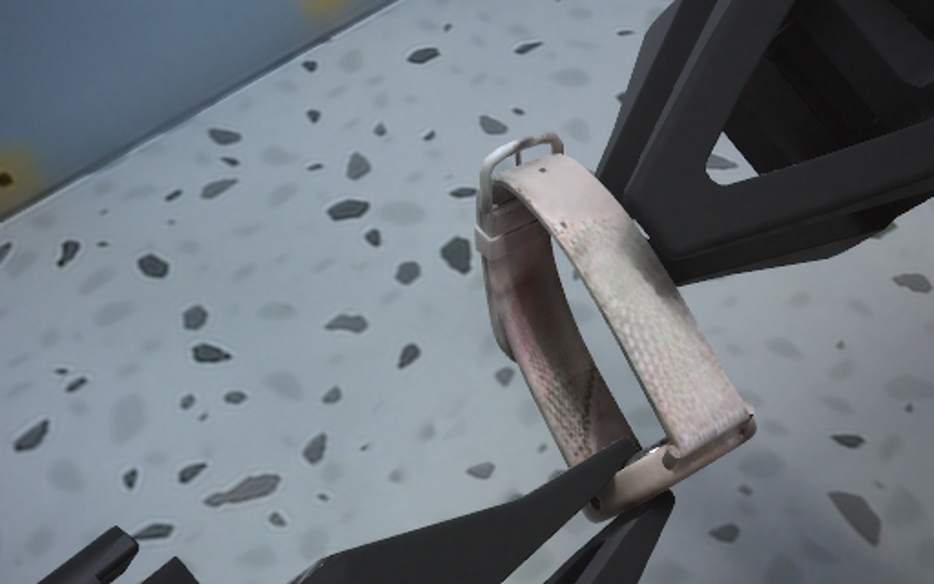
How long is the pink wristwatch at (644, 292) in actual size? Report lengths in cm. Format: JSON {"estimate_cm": 7.0}
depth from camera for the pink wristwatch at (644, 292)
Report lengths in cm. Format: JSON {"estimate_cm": 24.5}
